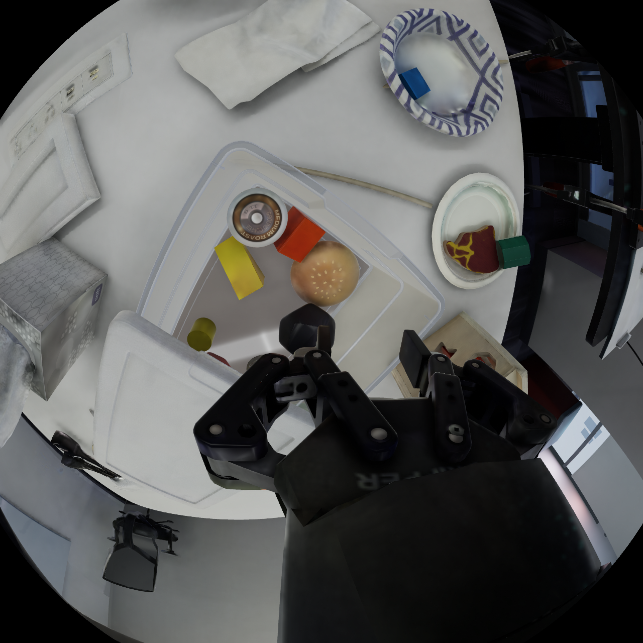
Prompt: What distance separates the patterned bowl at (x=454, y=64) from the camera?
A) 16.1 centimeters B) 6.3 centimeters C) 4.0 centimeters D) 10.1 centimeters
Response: A) 16.1 centimeters

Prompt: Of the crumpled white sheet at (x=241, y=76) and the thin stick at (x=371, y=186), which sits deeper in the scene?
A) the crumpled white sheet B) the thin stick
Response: B) the thin stick

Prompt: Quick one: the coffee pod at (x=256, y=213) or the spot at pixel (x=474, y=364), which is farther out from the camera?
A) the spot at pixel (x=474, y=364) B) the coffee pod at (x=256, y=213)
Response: B) the coffee pod at (x=256, y=213)

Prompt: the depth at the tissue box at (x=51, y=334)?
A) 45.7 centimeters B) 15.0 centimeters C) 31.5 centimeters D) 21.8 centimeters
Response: B) 15.0 centimeters

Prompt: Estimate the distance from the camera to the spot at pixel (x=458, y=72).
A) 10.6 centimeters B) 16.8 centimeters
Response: B) 16.8 centimeters

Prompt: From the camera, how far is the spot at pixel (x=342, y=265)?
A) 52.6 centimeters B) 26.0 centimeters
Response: B) 26.0 centimeters

